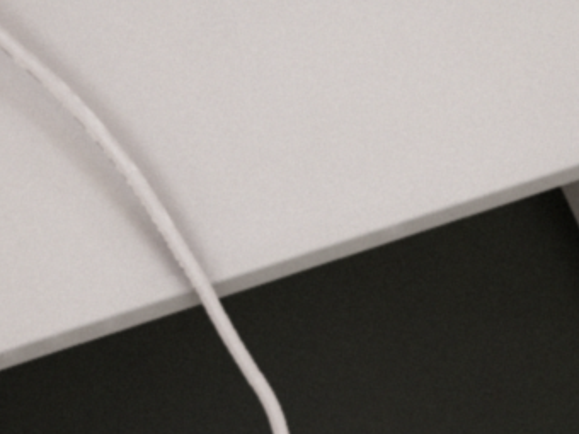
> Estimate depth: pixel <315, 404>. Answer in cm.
around 128 centimeters
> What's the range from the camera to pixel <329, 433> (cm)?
around 127 centimeters
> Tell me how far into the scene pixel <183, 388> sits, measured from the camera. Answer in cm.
around 126 centimeters
